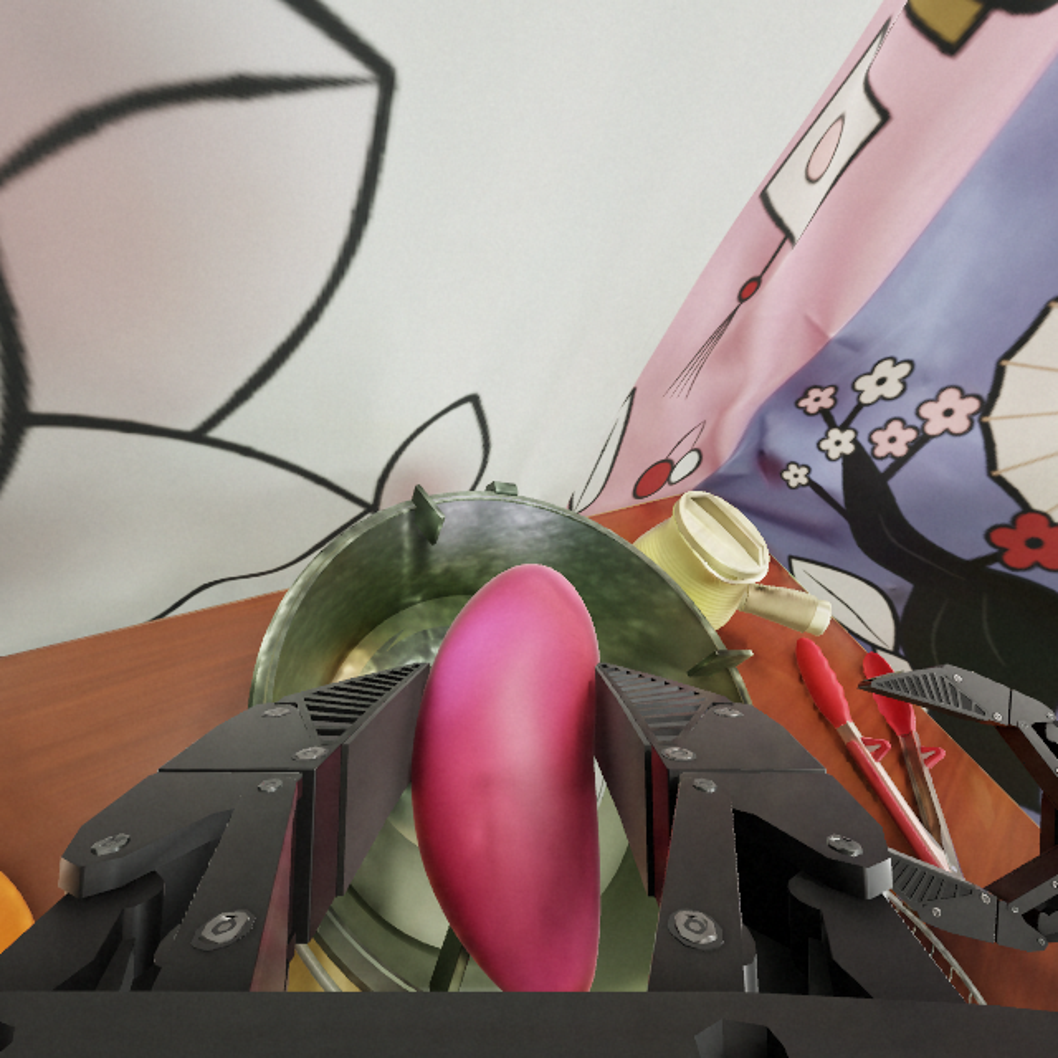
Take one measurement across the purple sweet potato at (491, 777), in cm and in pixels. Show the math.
Actual span ≈ 4.6 cm
Edge pixels: (412, 777), (594, 777)
Span in the image = 594 - 412 = 182 px
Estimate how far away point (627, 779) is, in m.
0.093
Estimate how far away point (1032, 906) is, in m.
0.261
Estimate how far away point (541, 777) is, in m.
0.106
